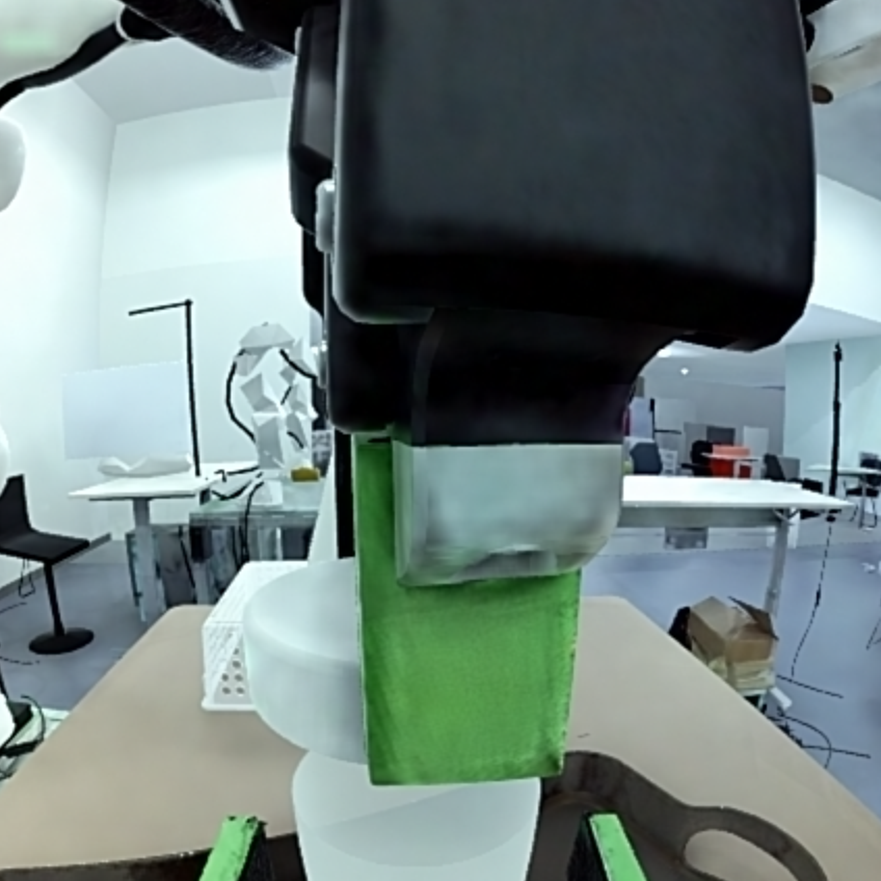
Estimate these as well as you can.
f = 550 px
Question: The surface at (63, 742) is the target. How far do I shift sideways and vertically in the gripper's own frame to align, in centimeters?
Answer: left 28, then down 14

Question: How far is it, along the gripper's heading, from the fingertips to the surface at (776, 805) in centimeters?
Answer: 13

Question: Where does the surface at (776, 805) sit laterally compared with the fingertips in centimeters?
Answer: right 24

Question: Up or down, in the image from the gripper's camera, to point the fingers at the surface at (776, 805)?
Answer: down

